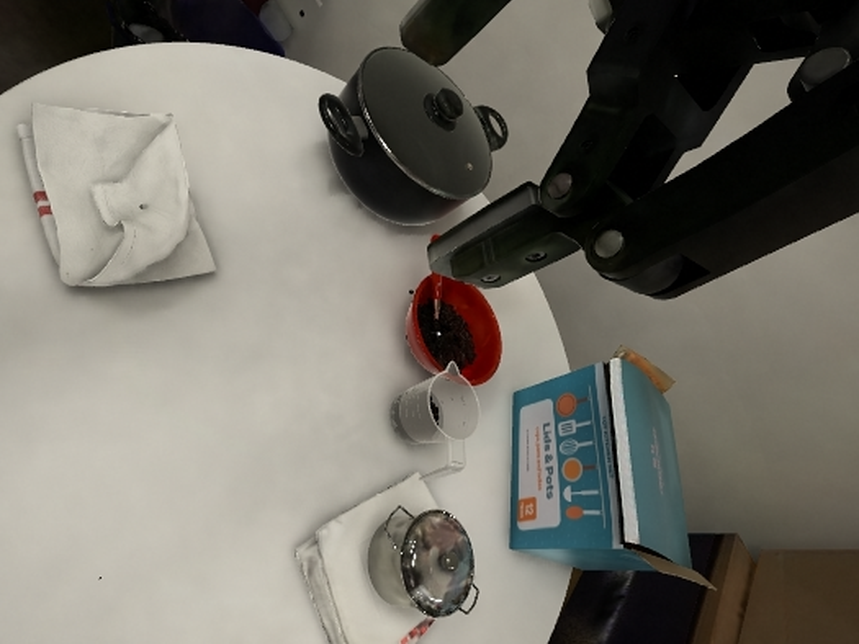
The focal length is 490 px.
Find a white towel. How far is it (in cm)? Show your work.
Location: (105, 178)
Endpoints: (90, 108), (138, 282)
Span in the image = √((138 − 90)² + (282 − 108)²) = 180 px
True span ≈ 17.4 cm
Distance = focal length × true span ÷ span in the image = 490 × 17.4 ÷ 180 = 47.4 cm
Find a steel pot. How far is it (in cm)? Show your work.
Location: (388, 545)
Endpoints: (392, 604), (393, 509)
Span in the image = √((393 − 392)² + (604 − 509)²) = 95 px
True span ≈ 9.9 cm
Distance = focal length × true span ÷ span in the image = 490 × 9.9 ÷ 95 = 51.1 cm
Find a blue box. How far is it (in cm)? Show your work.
Location: (616, 419)
Endpoints: (612, 570), (617, 349)
Span in the image = √((617 − 612)² + (570 − 349)²) = 221 px
True span ≈ 28.9 cm
Distance = focal length × true span ÷ span in the image = 490 × 28.9 ÷ 221 = 64.1 cm
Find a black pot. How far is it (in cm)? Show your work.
Location: (377, 177)
Endpoints: (323, 94), (430, 221)
Span in the image = √((430 − 323)² + (221 − 94)²) = 166 px
True span ≈ 23.1 cm
Distance = focal length × true span ÷ span in the image = 490 × 23.1 ÷ 166 = 68.2 cm
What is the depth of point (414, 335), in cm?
63.2
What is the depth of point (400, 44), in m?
1.144
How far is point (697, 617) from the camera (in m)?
0.891
